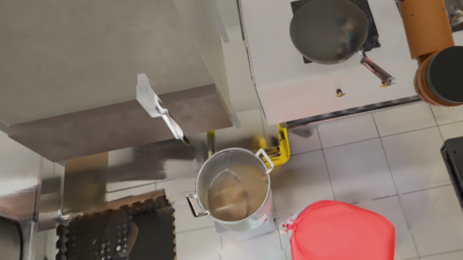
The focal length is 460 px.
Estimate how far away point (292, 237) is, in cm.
180.1
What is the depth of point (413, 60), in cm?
169.9
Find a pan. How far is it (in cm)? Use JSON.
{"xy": [322, 37], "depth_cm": 176.8}
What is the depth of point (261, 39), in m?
1.824
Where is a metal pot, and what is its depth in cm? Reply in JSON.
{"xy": [245, 200], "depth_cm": 194.8}
